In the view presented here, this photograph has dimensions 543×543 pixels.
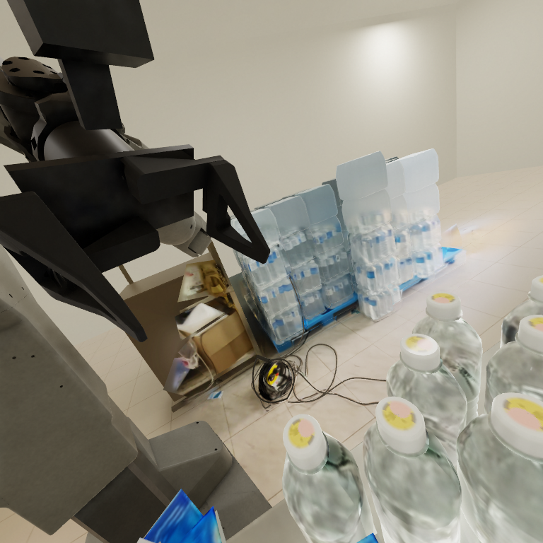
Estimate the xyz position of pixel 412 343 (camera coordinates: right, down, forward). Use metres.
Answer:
(0.122, 0.062, 0.184)

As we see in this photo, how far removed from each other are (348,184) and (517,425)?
1507mm

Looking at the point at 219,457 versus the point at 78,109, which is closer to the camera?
the point at 78,109

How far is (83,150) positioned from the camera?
13.7 cm

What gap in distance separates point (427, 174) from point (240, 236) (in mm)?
1920

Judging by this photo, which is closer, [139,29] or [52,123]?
[139,29]

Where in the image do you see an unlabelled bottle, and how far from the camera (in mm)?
(409, 458), 132 mm

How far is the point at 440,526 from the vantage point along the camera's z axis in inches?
5.21

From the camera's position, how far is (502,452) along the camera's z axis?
129 millimetres

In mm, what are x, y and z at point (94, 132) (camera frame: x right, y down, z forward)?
(-122, -96, 147)

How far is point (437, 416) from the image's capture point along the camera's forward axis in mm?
174

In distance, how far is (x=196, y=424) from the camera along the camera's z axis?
97.0cm

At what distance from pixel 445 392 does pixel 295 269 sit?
147.4 cm

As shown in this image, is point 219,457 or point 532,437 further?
point 219,457

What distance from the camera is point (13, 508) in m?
0.37

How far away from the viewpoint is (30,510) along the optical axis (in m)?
0.38

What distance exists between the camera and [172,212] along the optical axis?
0.621 feet

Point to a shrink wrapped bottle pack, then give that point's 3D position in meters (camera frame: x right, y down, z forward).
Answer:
(363, 218), at (0.615, -0.359, 1.436)

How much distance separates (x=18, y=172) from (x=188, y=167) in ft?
0.27
